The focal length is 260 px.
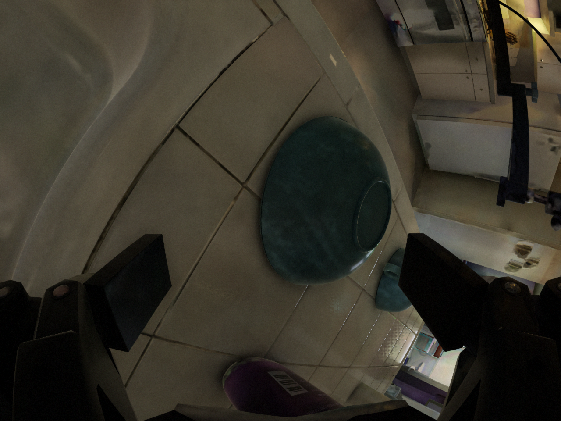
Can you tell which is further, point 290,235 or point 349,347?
point 349,347

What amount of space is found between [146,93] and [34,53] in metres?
0.244

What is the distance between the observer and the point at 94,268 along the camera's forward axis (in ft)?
0.350

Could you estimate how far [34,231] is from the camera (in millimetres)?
87

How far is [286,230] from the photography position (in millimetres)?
164

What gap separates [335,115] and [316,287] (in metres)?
0.154

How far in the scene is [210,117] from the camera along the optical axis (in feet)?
0.439

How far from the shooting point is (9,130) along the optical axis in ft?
0.537

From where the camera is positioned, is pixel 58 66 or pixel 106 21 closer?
pixel 106 21

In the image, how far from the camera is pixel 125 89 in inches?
4.14

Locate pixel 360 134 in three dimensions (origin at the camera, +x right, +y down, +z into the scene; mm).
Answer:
(62, -58, 187)

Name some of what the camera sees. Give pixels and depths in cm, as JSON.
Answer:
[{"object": "blue bowl", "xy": [339, 216], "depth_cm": 16.1}]

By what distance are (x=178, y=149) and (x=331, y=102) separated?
0.130 metres

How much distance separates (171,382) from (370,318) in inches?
11.73

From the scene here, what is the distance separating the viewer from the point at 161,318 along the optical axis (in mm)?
138

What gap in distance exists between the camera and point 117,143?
10.4 cm

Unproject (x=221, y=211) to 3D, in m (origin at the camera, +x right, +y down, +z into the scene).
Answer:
(-0.035, 0.000, 0.152)

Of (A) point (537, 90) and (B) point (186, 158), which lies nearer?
(B) point (186, 158)
